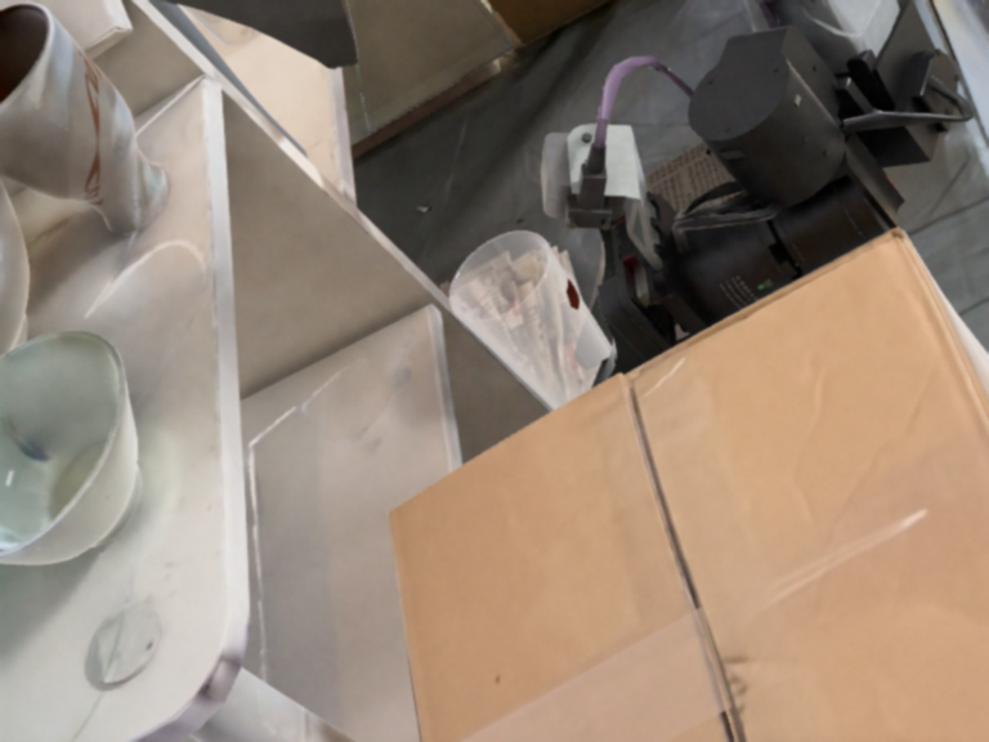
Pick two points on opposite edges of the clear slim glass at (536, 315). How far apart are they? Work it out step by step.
Real size ≈ 5.6 cm
Edges: (497, 355), (570, 282)
Apparent size = sqrt((570 - 497)^2 + (355 - 282)^2) = 103 px
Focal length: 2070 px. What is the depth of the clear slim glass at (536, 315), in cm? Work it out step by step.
Distance = focal length * real size / apparent size = 2070 * 5.6 / 103 = 112.5 cm
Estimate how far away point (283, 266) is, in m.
1.154
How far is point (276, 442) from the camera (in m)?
1.188
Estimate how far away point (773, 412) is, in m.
0.783
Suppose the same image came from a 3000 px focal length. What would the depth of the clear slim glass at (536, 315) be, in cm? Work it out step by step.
Distance = focal length * real size / apparent size = 3000 * 5.6 / 103 = 163.1 cm
